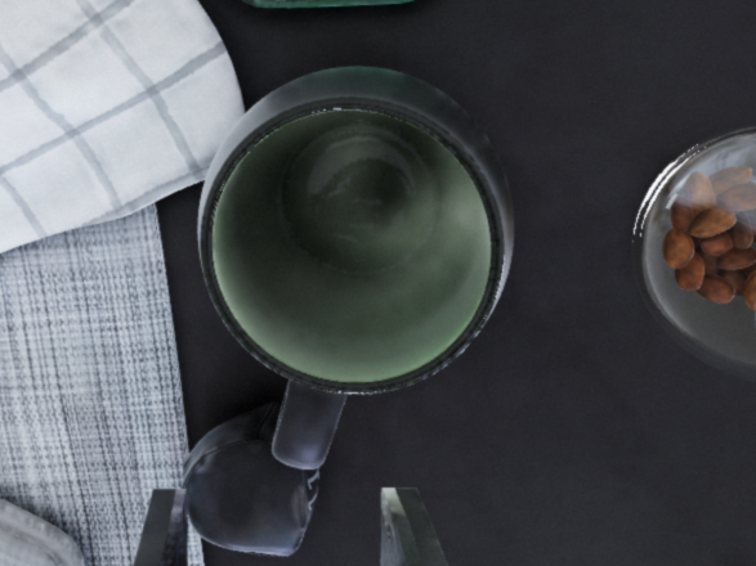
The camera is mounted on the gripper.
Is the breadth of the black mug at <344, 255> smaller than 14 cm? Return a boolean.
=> True
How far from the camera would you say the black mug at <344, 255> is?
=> 346 mm.
